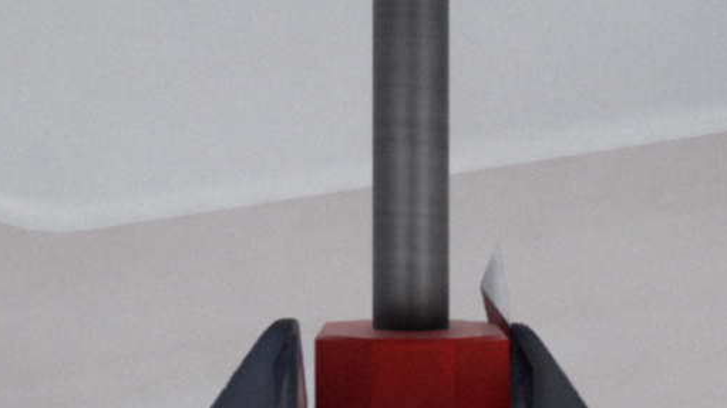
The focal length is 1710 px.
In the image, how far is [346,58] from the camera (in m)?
0.253

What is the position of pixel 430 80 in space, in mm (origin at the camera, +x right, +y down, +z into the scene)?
(4, -8, 108)

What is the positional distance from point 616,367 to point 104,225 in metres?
0.105

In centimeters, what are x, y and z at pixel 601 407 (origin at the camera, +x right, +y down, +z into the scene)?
(4.3, 3.7, 31.2)

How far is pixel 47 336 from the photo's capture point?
0.312m

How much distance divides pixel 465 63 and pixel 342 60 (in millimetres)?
18

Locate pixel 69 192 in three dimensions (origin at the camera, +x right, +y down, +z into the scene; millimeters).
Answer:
(-44, -2, 254)

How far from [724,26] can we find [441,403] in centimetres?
16.4

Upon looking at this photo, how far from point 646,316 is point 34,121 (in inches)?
4.75

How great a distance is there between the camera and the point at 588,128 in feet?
0.832

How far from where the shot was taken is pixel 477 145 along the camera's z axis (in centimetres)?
25.4

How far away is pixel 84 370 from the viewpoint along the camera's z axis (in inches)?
12.27

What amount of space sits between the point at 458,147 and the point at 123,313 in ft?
0.285

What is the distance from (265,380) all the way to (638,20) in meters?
0.158

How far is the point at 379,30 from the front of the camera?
0.109 meters

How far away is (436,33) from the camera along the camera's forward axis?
0.356 ft

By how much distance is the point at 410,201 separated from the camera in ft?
0.355

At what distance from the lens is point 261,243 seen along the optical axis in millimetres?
312
